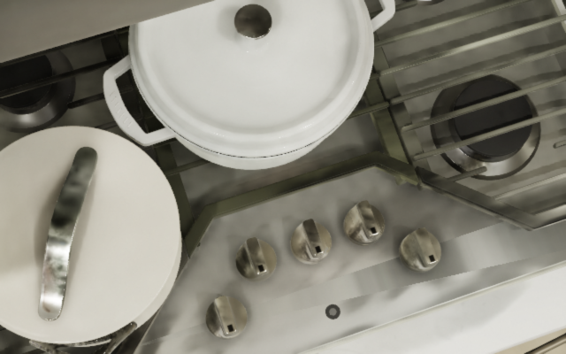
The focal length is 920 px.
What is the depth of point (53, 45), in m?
0.227
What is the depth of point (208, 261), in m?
1.000
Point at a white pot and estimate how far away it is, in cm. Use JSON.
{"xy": [118, 114], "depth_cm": 88.4}
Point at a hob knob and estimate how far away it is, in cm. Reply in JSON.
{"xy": [306, 239], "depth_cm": 97.4}
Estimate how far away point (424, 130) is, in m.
1.071
